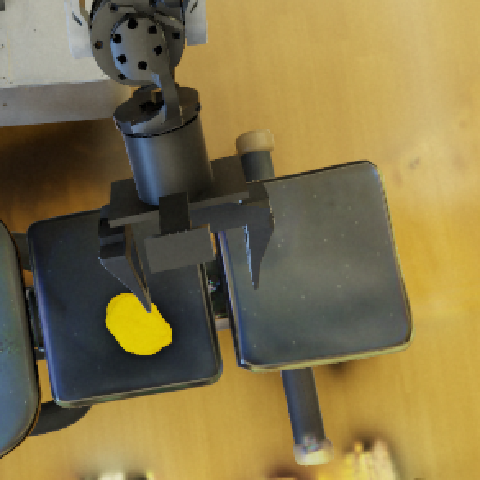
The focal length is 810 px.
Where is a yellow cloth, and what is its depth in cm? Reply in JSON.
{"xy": [148, 326], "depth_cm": 96.8}
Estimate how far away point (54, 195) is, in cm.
147.6
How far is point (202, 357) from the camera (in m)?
0.984
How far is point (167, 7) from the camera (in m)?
0.507
